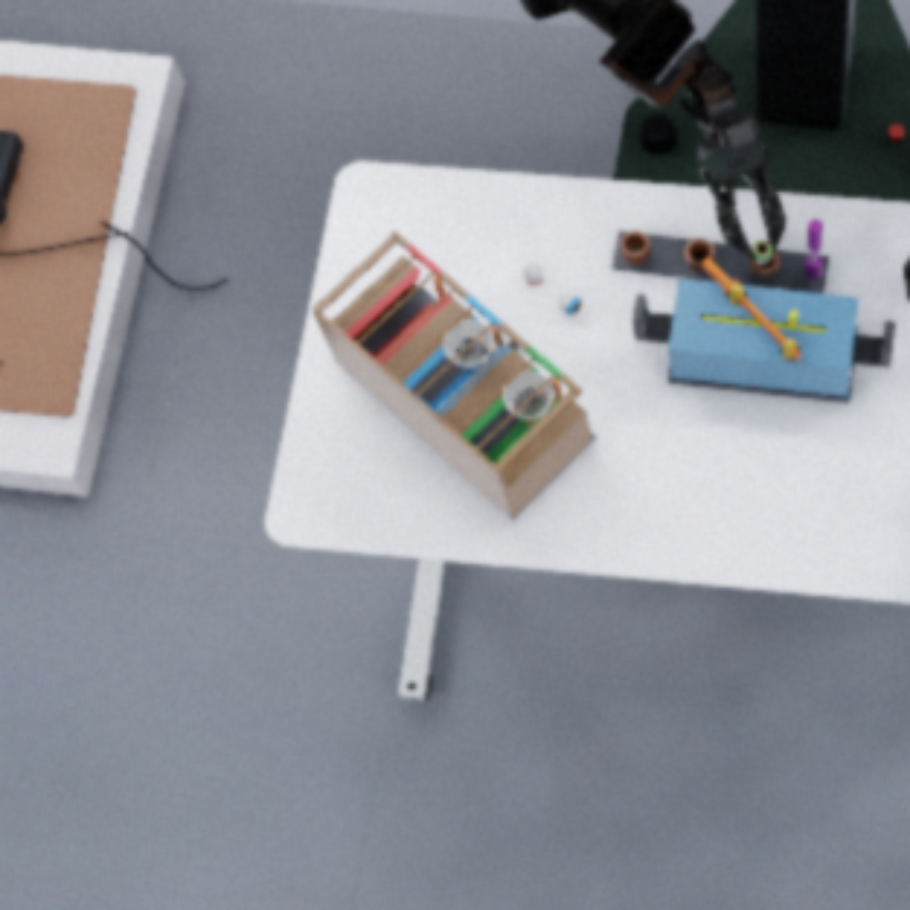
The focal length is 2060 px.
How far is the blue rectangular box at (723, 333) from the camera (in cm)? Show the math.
Real size ≈ 34.7 cm
Edges: (633, 324), (891, 351)
Size in the image = √((891 - 633)² + (351 - 324)²) = 259 px
Distance = focal length × real size / size in the image = 2060 × 34.7 / 259 = 276.0 cm
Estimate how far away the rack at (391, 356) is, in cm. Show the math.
Real size ≈ 38.6 cm
Edges: (346, 276), (563, 469)
Size in the image = √((563 - 346)² + (469 - 276)²) = 290 px
Distance = focal length × real size / size in the image = 2060 × 38.6 / 290 = 274.2 cm
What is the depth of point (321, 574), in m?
3.572
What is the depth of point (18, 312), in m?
3.685
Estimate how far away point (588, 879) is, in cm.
334.0
